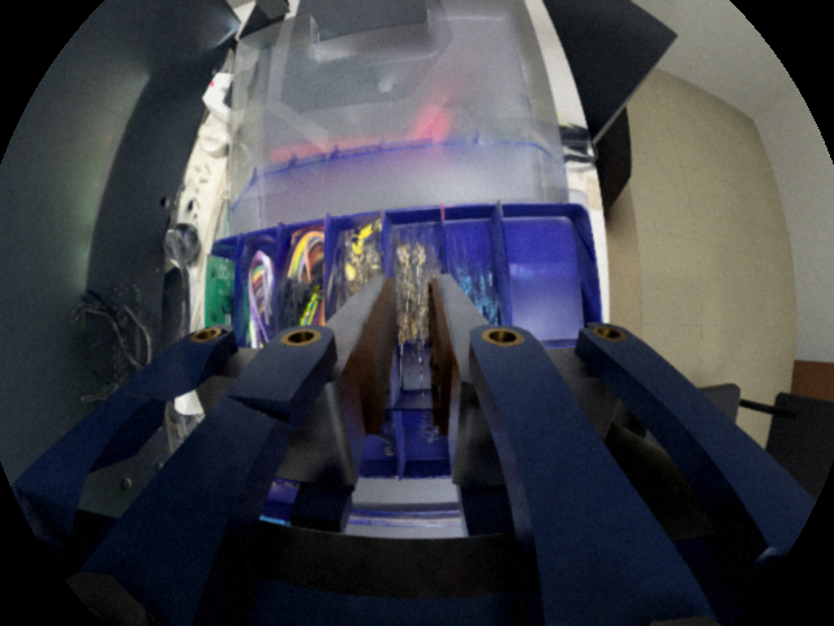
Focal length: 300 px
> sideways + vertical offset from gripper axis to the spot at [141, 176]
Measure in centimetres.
27.3 centimeters left and 9.5 centimeters up
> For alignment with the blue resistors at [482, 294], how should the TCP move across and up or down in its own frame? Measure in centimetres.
3.9 centimeters right and 1.6 centimeters down
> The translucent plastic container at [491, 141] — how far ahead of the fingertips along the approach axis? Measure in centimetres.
around 14.3 centimeters
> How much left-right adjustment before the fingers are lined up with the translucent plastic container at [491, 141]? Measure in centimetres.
5.8 centimeters right
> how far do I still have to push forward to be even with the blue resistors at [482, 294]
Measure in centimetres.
around 7.1 centimeters
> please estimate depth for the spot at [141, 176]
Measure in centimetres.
around 19.2 centimeters
